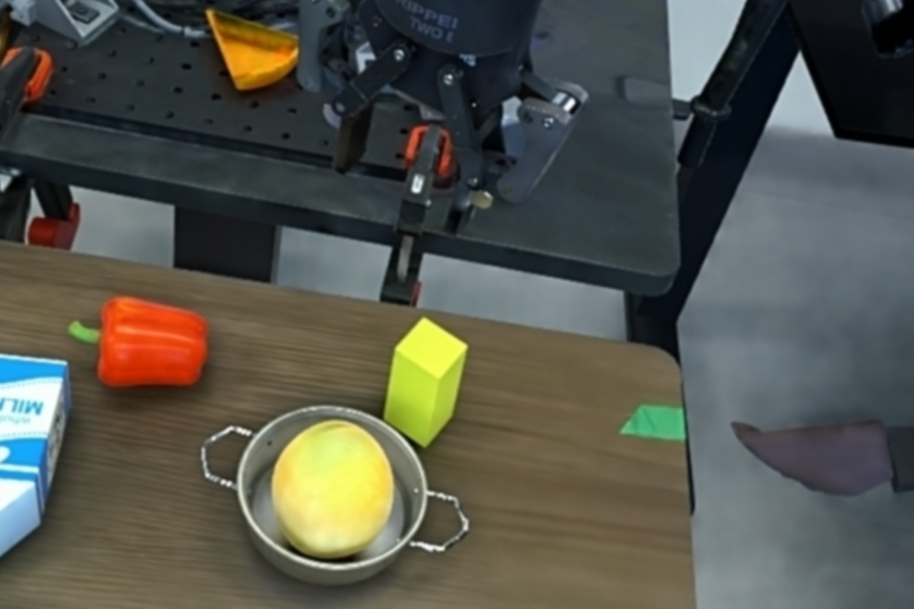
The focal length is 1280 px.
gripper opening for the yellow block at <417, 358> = 39 millimeters
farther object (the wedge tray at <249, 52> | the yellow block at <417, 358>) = the wedge tray
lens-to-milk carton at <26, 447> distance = 636 millimeters
